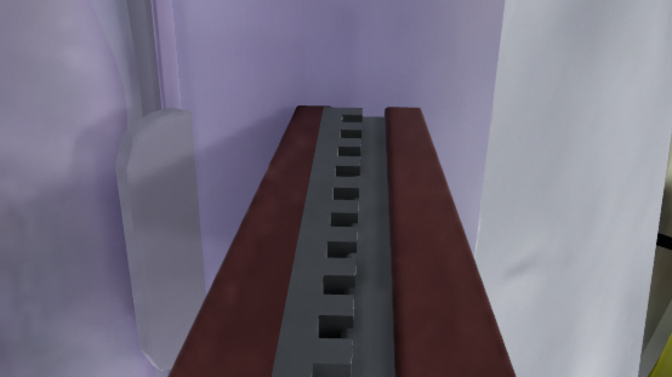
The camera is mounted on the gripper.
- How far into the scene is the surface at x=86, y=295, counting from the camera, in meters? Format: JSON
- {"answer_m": 0.068}
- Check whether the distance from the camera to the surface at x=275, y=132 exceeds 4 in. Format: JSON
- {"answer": false}
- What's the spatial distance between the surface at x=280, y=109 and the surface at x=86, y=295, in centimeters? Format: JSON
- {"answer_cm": 2.7}
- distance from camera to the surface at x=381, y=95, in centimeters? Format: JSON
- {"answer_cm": 8.3}
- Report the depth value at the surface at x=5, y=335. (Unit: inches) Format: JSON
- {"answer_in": 2.5}
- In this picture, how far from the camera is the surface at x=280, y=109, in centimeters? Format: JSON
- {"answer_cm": 7.0}
